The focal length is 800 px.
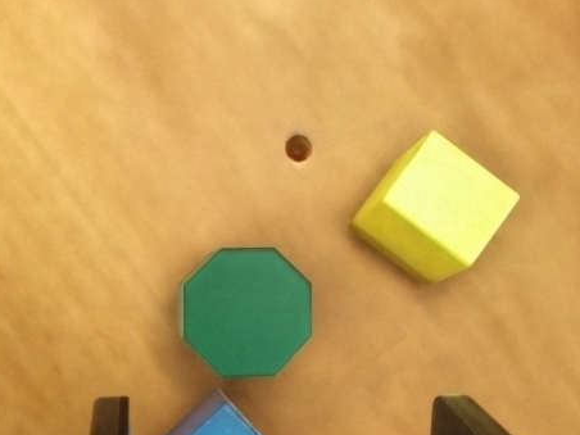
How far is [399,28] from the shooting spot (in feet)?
0.946

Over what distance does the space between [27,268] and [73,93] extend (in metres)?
0.062

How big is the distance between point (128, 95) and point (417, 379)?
137 millimetres

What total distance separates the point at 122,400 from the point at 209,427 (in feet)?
0.300

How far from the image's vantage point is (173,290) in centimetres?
26.6

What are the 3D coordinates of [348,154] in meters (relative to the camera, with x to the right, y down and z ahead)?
(0.019, -0.021, 0.281)

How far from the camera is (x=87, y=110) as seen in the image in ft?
0.871

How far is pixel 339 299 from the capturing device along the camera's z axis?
277mm

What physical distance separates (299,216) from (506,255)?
0.238 ft

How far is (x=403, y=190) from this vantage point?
0.831ft

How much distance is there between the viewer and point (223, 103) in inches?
10.82

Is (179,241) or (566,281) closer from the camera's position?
(179,241)

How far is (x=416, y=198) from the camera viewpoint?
25.4 centimetres

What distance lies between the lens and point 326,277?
0.277m

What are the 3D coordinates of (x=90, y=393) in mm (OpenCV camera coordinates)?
(-66, 59, 258)
